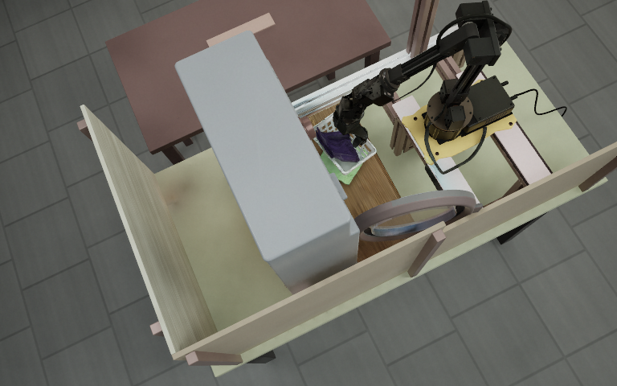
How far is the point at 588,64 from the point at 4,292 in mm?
2704

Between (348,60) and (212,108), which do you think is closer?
(212,108)

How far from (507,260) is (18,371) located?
199.1 centimetres

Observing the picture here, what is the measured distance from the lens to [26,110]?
7.944 ft

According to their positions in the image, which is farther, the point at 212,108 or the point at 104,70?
the point at 104,70

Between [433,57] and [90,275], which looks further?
[90,275]

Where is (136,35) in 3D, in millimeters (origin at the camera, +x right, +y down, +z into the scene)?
(-539, -494, 1619)

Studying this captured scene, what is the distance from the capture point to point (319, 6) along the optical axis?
1.604m

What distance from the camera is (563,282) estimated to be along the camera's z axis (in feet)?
6.571

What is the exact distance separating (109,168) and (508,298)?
1588mm

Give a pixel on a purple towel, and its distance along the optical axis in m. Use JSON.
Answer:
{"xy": [344, 151], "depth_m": 1.268}

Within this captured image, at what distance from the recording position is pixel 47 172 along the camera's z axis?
2312 mm

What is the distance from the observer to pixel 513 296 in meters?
2.000

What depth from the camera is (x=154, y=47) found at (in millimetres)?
1600

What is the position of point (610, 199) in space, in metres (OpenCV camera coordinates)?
(1.229, 0.028, 2.092)

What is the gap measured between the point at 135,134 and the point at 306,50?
1.118 meters

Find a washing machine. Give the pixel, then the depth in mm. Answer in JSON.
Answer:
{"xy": [274, 137], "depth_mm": 803}

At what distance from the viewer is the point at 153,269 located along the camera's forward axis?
100.9 centimetres

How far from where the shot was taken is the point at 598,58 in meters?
2.296
